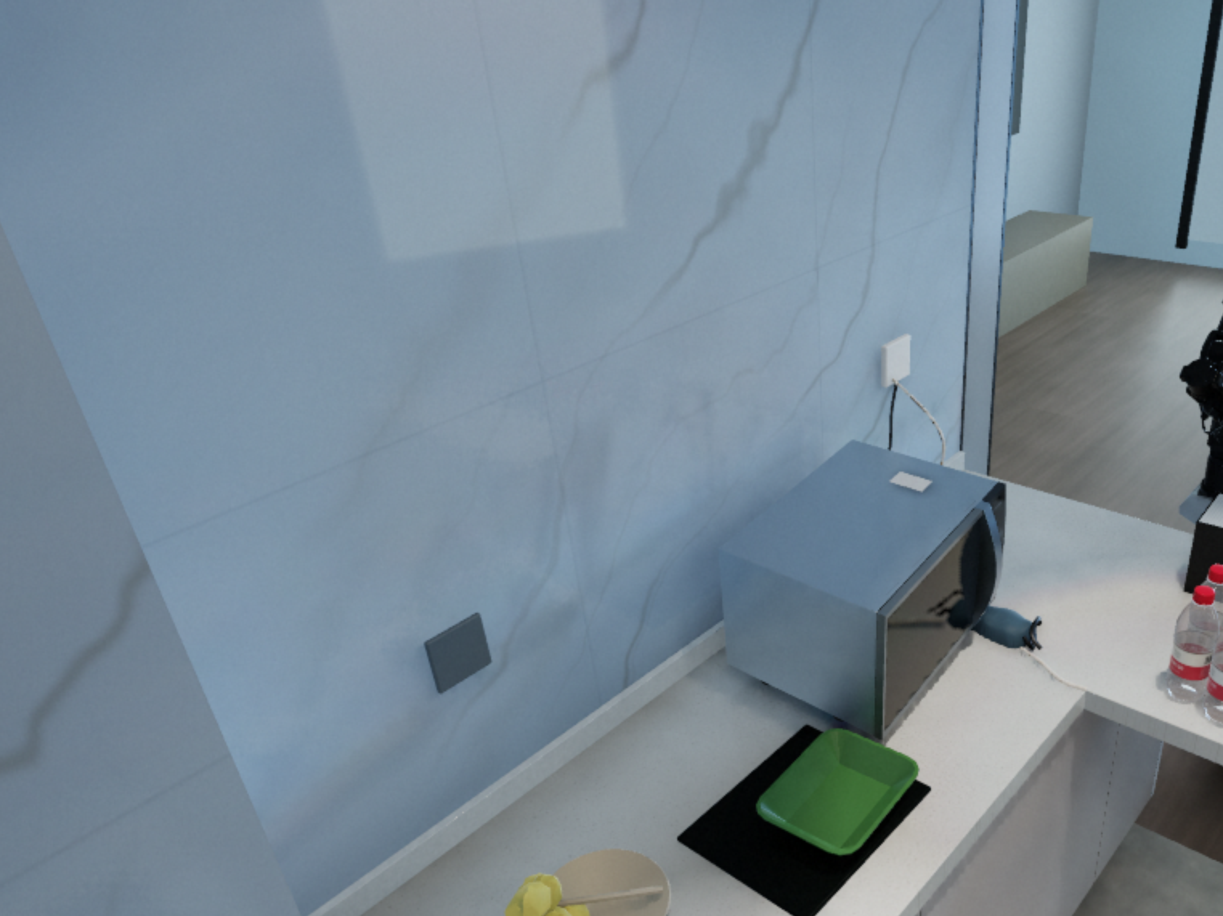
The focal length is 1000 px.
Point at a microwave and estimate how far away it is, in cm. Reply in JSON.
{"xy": [930, 539], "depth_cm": 155.2}
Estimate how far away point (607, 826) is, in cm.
145.2
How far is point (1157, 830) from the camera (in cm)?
239.3
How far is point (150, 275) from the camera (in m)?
0.940
